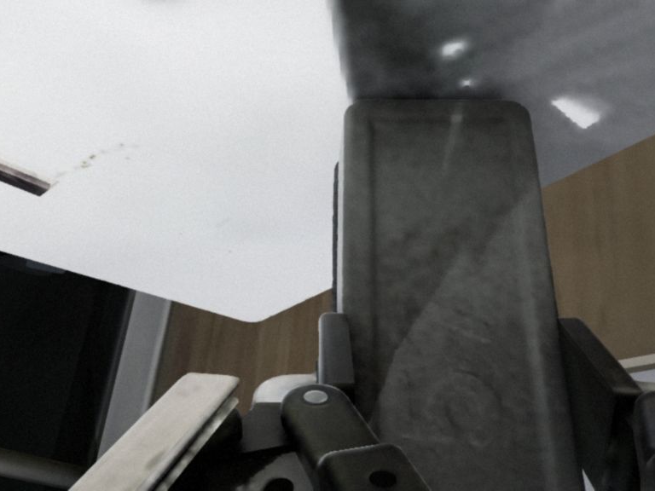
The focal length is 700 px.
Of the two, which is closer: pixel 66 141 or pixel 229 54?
pixel 229 54

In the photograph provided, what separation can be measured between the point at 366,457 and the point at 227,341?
0.827 meters

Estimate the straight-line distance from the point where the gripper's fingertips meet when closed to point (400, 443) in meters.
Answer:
0.030

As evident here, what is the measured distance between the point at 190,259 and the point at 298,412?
198mm

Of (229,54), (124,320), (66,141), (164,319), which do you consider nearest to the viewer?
(229,54)

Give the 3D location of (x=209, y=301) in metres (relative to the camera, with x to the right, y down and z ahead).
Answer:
(-0.059, 0.028, 0.347)

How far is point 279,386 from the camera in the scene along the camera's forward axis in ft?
0.439

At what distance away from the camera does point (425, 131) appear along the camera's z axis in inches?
7.33

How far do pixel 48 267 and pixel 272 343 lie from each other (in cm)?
40.8

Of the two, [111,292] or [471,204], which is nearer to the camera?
[471,204]

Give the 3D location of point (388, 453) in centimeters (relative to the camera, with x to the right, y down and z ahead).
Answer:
(0.8, 2.9, 9.7)

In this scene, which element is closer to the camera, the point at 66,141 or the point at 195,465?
the point at 195,465

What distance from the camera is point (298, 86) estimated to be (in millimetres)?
198

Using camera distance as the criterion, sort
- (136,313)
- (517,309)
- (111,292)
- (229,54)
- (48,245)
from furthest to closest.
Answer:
1. (111,292)
2. (136,313)
3. (48,245)
4. (229,54)
5. (517,309)

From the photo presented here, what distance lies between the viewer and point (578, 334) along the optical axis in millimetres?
152

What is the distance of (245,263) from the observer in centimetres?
30.5

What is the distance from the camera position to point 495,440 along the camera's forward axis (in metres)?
0.148

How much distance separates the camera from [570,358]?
0.151 meters

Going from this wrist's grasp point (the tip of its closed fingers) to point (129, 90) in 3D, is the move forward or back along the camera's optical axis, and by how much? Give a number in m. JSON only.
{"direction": "forward", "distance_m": 0.034}

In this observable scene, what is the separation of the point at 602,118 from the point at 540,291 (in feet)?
0.235

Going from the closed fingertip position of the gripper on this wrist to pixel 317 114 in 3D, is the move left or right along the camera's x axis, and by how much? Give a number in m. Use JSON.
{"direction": "left", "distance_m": 0.031}

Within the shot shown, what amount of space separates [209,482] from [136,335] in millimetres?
1050

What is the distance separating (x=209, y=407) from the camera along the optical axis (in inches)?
4.30

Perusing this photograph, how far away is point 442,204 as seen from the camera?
6.91 inches

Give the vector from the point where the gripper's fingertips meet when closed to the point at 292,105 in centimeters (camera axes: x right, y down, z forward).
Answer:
(-3.8, -6.5, 3.8)

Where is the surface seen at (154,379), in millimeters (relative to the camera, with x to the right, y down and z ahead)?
(-250, 195, 1011)
